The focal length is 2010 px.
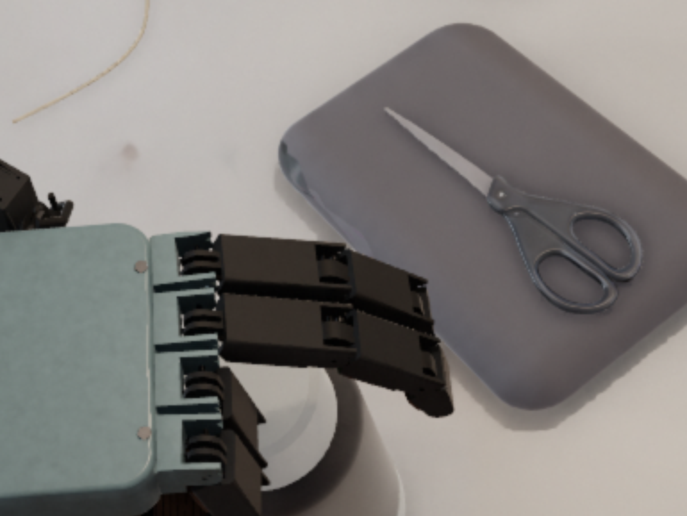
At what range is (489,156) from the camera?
1125 mm

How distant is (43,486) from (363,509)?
311 mm

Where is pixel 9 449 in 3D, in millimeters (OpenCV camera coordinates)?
(-119, 68, 719)

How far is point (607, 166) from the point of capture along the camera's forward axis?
3.655ft

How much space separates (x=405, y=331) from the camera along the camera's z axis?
78.7cm

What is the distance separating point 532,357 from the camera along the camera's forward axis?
3.561ft

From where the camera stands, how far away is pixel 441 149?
3.691 ft

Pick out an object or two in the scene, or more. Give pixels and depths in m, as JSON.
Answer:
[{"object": "scissors", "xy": [552, 218], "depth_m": 1.101}]

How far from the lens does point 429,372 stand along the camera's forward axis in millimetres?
794

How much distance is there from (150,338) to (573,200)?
42.6cm

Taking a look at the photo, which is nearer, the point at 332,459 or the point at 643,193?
the point at 332,459

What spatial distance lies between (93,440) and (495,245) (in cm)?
43.1

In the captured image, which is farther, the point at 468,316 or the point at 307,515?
the point at 468,316

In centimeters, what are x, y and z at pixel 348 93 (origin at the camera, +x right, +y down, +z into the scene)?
(0.3, -9.4, 115.2)

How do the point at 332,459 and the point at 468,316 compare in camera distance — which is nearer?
the point at 332,459

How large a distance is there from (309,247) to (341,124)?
375 mm

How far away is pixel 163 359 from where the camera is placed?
73.4 centimetres

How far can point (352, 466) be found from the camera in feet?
3.06
